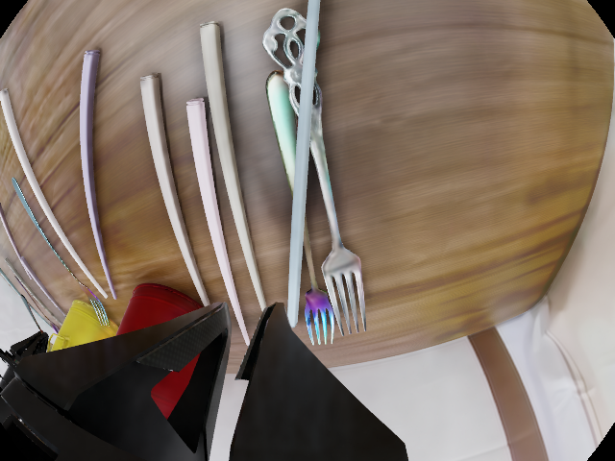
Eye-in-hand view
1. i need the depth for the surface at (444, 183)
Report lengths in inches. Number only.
5.0
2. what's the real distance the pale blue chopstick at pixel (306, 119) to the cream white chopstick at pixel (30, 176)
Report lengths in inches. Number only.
9.1
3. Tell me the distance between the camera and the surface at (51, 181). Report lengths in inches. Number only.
4.8
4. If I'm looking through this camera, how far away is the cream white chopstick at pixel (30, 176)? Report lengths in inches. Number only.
4.3
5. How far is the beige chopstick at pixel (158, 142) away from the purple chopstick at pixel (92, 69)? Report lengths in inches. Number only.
2.5
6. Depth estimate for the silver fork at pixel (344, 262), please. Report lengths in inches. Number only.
6.4
